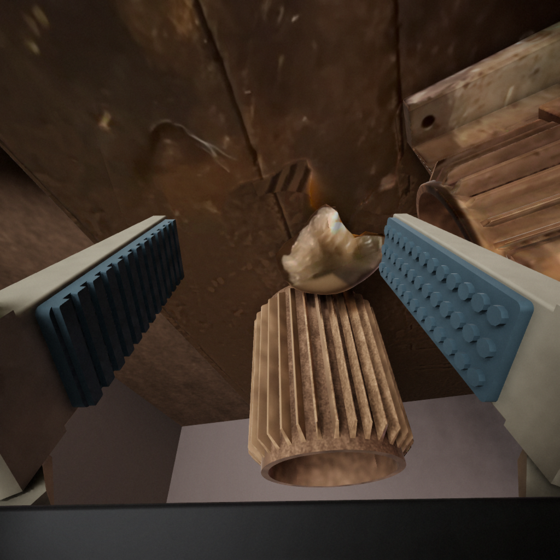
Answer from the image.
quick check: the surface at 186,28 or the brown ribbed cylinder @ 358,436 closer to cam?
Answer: the surface at 186,28
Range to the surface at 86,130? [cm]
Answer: around 25.6 cm
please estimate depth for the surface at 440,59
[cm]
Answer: around 22.5 cm
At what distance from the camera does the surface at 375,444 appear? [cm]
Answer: around 25.5 cm
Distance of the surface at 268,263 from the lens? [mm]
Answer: around 367 mm
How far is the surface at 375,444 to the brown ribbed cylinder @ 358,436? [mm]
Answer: around 16 mm
